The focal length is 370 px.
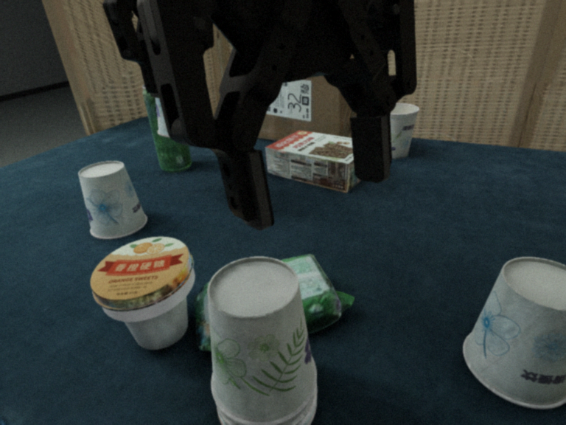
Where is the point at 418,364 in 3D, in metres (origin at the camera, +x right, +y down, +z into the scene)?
(0.106, 0.119, 0.285)

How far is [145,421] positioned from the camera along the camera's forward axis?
0.846ft

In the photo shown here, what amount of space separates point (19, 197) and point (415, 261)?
607mm

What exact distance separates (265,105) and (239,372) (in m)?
0.148

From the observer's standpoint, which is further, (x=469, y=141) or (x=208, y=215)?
(x=469, y=141)

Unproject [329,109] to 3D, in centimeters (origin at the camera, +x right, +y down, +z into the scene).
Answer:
(8.4, -18.6, 66.1)

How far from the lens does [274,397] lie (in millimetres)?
216

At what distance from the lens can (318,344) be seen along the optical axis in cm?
30.7

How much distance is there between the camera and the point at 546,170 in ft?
1.872

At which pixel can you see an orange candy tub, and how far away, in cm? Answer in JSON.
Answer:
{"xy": [153, 311], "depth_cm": 27.3}

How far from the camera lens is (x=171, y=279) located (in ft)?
0.901

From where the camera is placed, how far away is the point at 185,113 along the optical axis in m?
0.138

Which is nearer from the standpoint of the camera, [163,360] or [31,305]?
[163,360]

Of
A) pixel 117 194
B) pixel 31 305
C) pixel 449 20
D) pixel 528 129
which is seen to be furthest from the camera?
pixel 528 129

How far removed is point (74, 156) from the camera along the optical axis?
0.750 m

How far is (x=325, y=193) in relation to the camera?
1.786 ft

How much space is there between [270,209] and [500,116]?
1.257 meters

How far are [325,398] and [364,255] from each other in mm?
178
